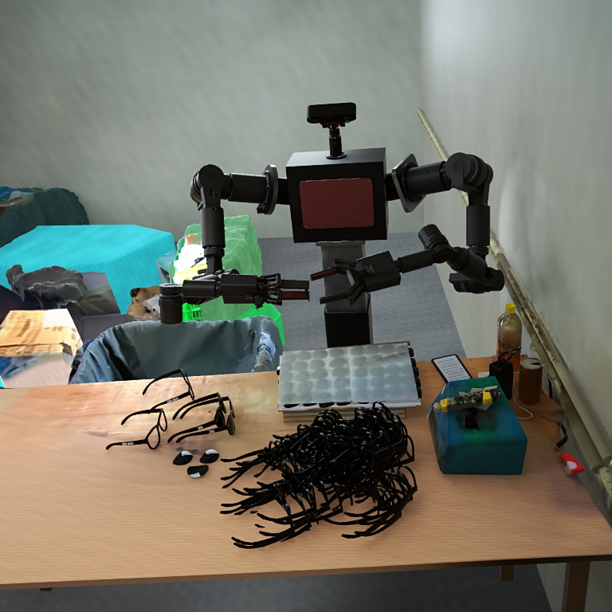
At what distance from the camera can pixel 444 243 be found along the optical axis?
75.15 inches

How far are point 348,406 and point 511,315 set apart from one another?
54.7 cm

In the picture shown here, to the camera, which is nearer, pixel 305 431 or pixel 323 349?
pixel 305 431

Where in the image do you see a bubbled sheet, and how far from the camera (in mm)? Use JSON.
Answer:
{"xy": [323, 384], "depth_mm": 2002}

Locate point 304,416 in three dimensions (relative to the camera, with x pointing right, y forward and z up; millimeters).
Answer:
(-3, 1941, -308)

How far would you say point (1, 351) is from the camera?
9.761ft

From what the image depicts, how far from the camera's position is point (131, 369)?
2.652 m

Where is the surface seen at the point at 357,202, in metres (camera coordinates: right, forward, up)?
(0.166, 2.251, 0.334)

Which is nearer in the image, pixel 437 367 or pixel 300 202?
pixel 437 367

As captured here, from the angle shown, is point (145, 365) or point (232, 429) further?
point (145, 365)

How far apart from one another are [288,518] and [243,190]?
1.119 meters

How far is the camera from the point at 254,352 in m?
2.628

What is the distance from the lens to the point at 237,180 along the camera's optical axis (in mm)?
2267

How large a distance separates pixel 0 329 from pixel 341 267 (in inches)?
77.37

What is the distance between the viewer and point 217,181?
2.203m

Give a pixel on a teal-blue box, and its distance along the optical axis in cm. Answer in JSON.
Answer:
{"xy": [492, 454], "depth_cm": 164.8}

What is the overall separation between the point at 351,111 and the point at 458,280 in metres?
0.616

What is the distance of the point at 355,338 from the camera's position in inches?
98.12

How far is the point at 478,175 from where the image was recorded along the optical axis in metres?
2.102
